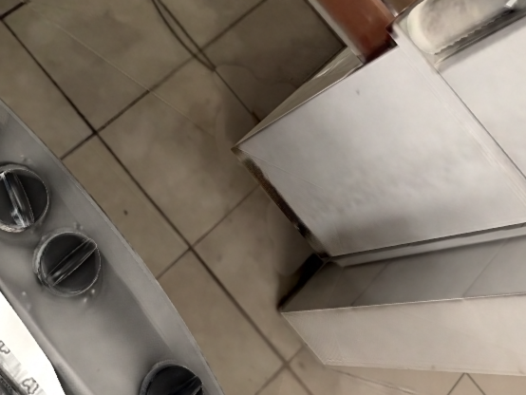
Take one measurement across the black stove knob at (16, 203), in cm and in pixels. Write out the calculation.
True size ~ 5.0 cm
Endpoints: (16, 169), (16, 231)
Size in pixels = 231 - 169 = 62 px
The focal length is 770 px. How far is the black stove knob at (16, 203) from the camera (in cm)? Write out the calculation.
Depth = focal length * true size / size in pixels = 770 * 5.0 / 62 = 62.1 cm
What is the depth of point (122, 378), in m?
0.627
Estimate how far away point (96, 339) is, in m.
0.629
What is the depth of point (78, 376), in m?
0.614
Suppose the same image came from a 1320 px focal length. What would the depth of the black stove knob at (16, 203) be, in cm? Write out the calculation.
Depth = focal length * true size / size in pixels = 1320 * 5.0 / 62 = 106.5 cm
